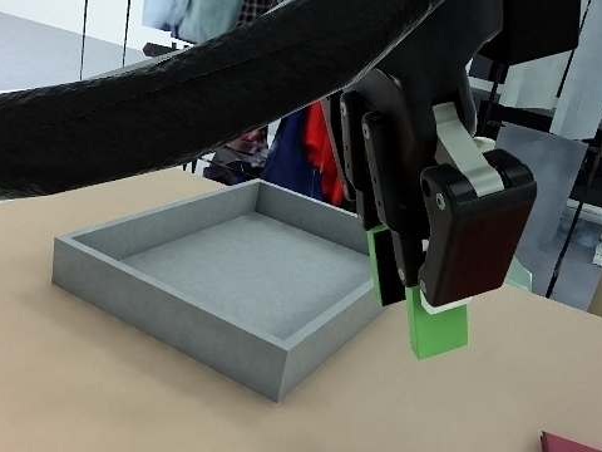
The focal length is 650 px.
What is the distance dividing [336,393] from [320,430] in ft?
0.138

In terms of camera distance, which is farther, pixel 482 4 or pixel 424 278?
pixel 424 278

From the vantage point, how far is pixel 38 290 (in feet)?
1.582

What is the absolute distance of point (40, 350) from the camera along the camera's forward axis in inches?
16.32

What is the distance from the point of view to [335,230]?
26.35 inches

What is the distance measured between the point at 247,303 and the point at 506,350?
0.707ft

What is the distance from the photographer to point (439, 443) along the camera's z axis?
405 mm

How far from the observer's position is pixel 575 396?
0.490m

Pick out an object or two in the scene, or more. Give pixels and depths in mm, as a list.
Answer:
- box (304, 281): 573 mm

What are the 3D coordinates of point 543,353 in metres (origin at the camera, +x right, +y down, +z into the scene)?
(0.202, 0.106, 0.544)

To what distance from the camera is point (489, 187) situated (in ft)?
0.612

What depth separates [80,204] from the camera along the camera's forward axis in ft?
2.141

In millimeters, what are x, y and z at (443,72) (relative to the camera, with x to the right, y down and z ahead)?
(43, -46, 196)

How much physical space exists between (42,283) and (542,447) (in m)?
0.372

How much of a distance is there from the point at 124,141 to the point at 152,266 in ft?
1.405

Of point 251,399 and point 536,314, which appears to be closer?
point 251,399

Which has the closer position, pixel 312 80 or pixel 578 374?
pixel 312 80

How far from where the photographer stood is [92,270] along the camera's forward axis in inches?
18.44
